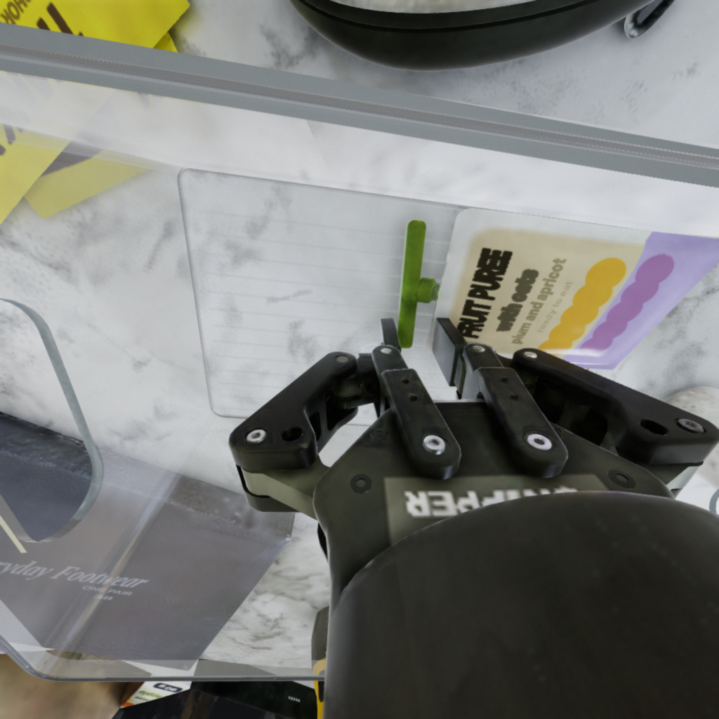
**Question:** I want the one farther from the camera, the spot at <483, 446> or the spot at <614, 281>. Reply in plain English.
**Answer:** Farther: the spot at <614, 281>

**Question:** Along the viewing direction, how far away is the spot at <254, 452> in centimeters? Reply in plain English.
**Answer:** Close to 7.6 cm.

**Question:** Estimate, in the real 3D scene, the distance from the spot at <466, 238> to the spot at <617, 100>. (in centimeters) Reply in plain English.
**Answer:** Estimated: 8.9 cm.

